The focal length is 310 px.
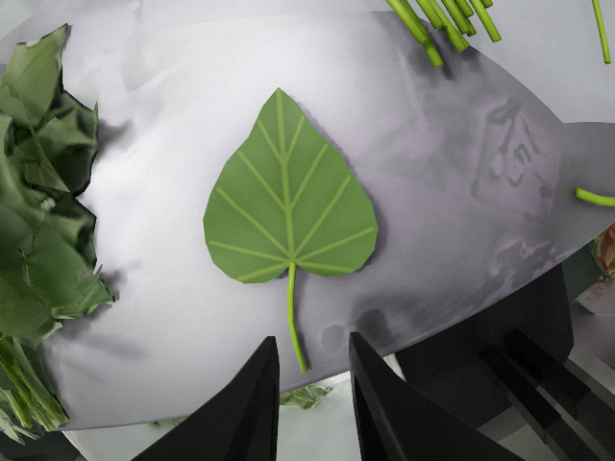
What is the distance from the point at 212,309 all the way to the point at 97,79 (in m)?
0.137

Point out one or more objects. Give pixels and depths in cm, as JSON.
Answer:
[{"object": "green leaf", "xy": [307, 186], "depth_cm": 12.7}]

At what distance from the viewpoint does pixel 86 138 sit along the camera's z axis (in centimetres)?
12.0

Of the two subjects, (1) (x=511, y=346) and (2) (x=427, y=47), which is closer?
(2) (x=427, y=47)

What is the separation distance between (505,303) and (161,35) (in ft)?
3.099

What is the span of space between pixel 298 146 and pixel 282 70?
3.8cm

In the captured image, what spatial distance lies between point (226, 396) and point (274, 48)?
5.33 inches

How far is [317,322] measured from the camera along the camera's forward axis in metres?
0.145

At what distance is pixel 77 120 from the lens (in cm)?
12.1

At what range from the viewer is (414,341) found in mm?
147

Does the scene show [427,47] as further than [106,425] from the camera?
No

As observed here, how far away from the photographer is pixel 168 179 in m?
0.134

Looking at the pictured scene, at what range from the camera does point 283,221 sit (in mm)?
127

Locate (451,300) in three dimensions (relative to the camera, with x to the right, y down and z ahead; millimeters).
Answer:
(73, 35, 143)

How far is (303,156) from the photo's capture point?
0.413ft

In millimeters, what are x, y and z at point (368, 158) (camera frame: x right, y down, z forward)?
(27, -31, 132)

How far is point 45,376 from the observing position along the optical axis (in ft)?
0.499
